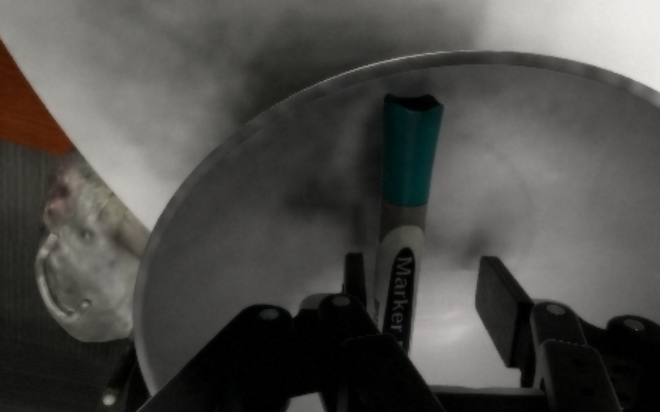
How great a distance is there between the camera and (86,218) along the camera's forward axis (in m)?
0.777

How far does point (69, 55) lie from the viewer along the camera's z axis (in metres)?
0.162

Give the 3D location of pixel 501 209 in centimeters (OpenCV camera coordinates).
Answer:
(6.8, 0.1, 17.7)

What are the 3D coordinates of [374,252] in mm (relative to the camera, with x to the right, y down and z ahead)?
(19, 19, 190)

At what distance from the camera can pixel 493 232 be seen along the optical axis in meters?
0.182

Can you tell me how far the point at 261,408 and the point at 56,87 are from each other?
132 mm

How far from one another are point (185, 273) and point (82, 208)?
0.749 m

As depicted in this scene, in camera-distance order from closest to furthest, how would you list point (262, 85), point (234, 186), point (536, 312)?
point (536, 312) → point (234, 186) → point (262, 85)

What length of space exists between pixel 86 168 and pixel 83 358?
0.694m

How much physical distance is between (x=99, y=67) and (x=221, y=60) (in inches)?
1.69

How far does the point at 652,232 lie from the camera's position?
14.2cm

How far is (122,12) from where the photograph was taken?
15.4 cm

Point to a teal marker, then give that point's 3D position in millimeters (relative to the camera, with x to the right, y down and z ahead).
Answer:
(398, 296), at (24, 31, 158)

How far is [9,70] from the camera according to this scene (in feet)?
3.001

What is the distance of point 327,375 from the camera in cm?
12.1

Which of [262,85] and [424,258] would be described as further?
[424,258]

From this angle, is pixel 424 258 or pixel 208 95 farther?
pixel 424 258

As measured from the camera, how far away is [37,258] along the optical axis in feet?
2.743
